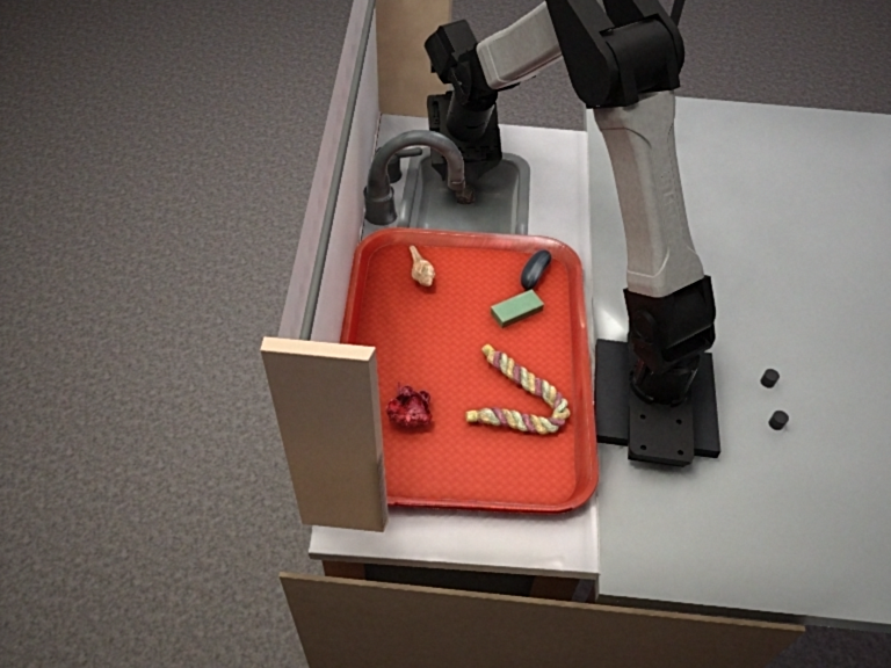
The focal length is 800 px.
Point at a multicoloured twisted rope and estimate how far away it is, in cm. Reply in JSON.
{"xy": [545, 428], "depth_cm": 90.0}
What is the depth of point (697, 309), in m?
0.832
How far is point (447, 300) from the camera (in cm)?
102.8
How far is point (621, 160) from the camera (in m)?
0.792
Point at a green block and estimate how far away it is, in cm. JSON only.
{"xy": [528, 300], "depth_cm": 101.4}
